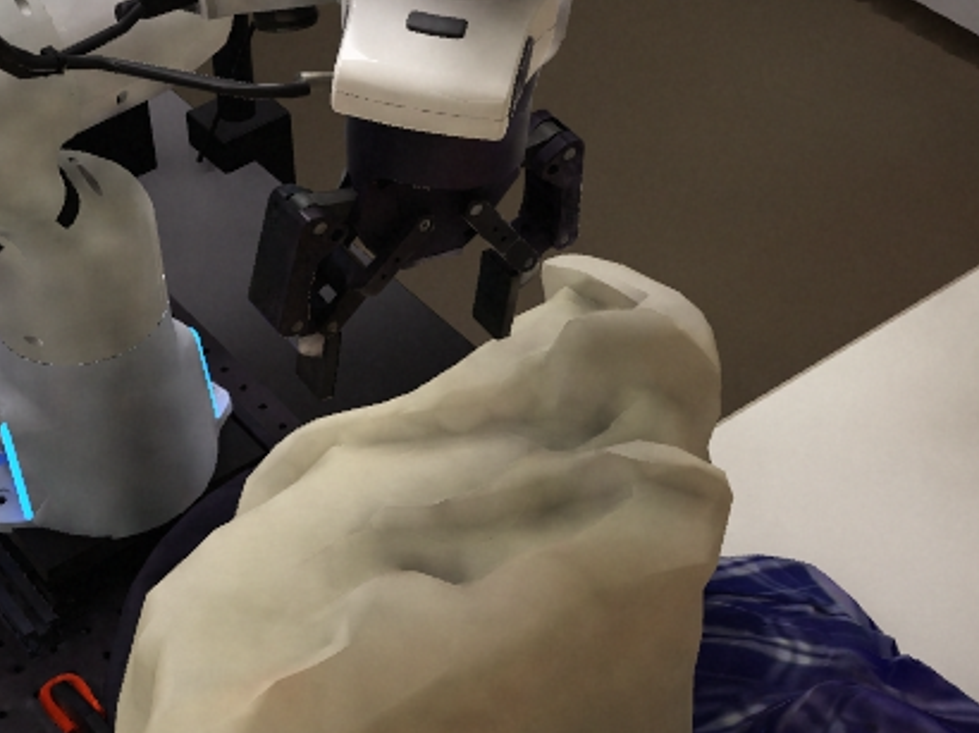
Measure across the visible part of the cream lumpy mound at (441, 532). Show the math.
True size ≈ 23.1 cm
Opposite edges: (210, 532), (725, 532)
Apparent size = 725 − 210 = 515 px
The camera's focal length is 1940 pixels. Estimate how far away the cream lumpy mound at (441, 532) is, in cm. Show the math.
Distance = focal length × true size / apparent size = 1940 × 23.1 / 515 = 87.0 cm
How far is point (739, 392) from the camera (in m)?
2.601
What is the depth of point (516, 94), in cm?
70.3
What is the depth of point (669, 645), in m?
0.864
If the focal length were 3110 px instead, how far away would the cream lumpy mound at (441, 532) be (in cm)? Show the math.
Distance = focal length × true size / apparent size = 3110 × 23.1 / 515 = 139.5 cm
